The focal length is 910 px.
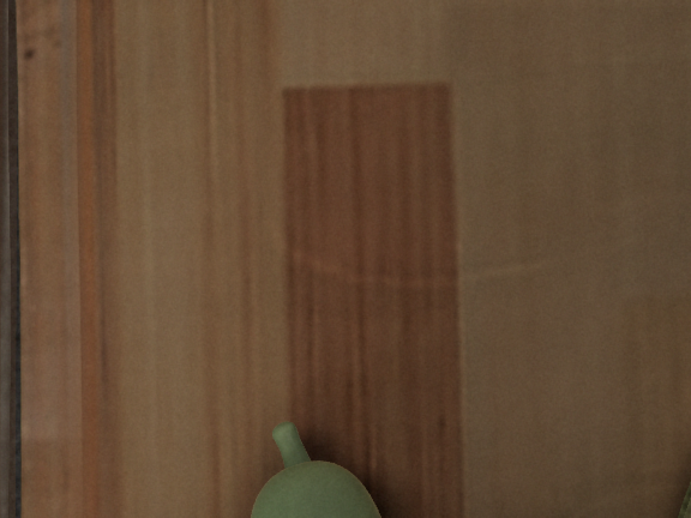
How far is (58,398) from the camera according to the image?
0.164 m

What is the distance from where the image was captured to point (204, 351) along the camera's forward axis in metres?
0.164

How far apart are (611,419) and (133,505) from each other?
0.087 metres

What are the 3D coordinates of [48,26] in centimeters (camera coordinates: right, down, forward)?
(-5.4, -4.3, 16.7)

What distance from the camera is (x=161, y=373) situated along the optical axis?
6.45 inches

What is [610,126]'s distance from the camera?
16.4 centimetres

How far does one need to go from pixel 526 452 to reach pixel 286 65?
82mm

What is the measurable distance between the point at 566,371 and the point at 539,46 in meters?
0.059

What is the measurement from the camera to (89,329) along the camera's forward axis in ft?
0.539

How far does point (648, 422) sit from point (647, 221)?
0.118 ft

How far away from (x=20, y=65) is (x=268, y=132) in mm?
47

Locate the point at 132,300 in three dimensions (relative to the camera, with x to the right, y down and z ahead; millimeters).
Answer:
(-39, 7, 164)

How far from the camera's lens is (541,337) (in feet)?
0.533

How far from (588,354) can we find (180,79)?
0.292 feet

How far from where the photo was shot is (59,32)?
6.55 inches

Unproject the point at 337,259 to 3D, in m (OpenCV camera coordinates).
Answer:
(-0.001, 0.000, 0.164)

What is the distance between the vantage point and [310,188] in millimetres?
164

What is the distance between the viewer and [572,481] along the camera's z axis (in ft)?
0.530
